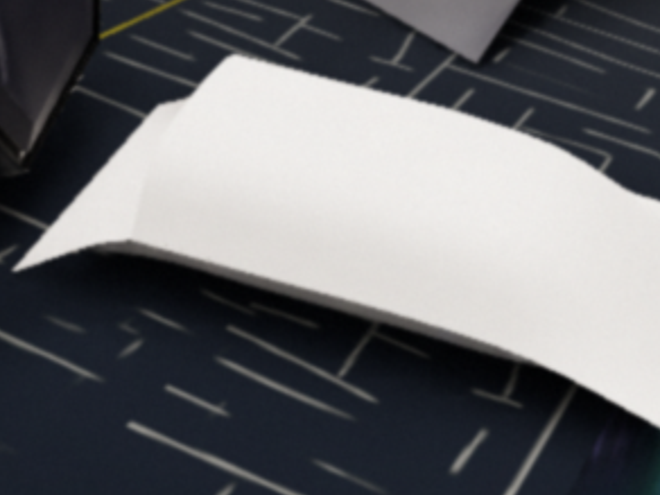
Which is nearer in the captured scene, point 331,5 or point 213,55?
point 213,55

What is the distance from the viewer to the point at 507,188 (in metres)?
0.276

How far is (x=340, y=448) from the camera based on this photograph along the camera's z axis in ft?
0.835

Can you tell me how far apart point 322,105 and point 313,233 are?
3.7 centimetres

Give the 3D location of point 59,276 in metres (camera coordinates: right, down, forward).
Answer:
(-0.056, 0.006, 0.286)

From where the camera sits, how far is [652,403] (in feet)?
0.848

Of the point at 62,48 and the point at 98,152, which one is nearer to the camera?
the point at 62,48

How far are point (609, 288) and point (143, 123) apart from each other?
128mm

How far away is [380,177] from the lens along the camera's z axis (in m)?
0.273

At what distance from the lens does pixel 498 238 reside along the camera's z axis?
265 millimetres

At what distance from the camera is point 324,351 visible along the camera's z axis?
0.906ft

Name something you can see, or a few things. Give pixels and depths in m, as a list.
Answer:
- small white pouch (577, 247): 0.271 m

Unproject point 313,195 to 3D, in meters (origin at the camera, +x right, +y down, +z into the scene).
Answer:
(-0.003, -0.010, 0.269)

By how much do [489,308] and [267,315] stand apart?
49mm

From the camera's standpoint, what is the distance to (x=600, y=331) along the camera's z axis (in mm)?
263

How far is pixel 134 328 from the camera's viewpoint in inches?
10.85

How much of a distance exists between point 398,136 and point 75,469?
9.6 cm

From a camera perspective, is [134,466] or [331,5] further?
[331,5]
